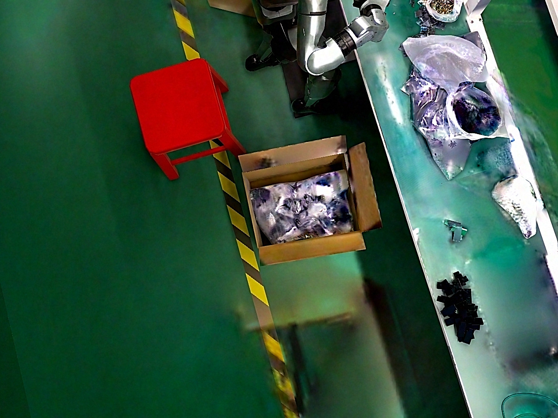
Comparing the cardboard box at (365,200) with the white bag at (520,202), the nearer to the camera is the white bag.
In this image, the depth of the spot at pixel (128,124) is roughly 7.8 ft.
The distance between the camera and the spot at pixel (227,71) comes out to 7.8 ft.
